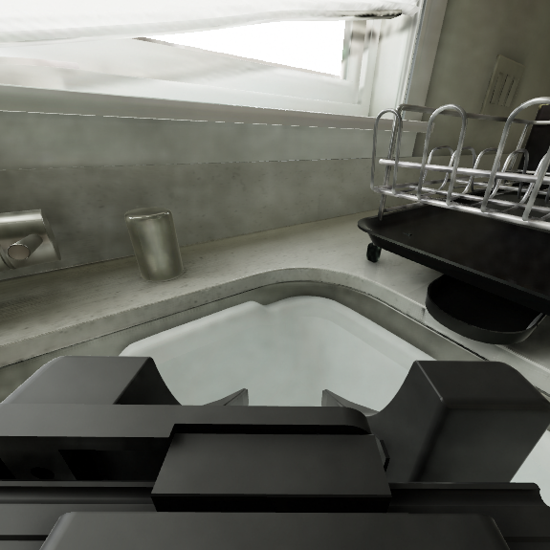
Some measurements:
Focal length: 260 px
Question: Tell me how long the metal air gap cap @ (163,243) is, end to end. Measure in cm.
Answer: 7.4 centimeters

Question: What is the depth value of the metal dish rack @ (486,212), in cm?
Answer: 19.9 centimeters

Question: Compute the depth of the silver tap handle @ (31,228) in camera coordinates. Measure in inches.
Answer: 8.1 inches

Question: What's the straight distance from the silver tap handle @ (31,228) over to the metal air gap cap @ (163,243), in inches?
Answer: 3.7 inches

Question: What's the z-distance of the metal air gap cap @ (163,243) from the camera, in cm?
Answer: 26.3 centimeters

